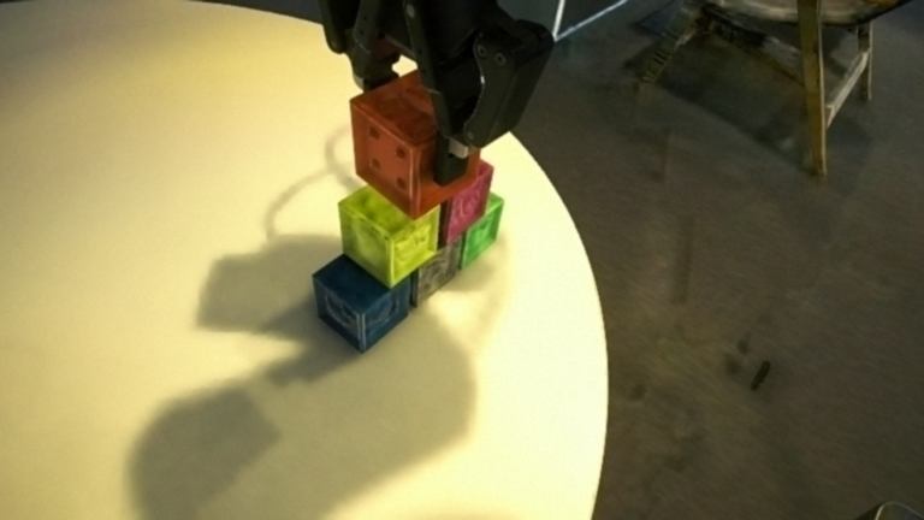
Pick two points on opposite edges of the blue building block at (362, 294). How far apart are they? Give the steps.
True size ≈ 7.5 cm
Edge pixels: (333, 260), (392, 328)
Size in pixels = √((392 − 333)² + (328 − 260)²) = 90 px
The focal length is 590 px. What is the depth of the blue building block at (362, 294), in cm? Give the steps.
Depth = focal length × true size ÷ size in pixels = 590 × 7.5 ÷ 90 = 49.2 cm
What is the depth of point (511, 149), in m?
0.668
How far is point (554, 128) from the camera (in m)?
2.011
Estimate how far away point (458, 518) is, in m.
0.390
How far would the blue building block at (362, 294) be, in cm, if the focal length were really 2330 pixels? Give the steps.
Depth = focal length × true size ÷ size in pixels = 2330 × 7.5 ÷ 90 = 194.2 cm
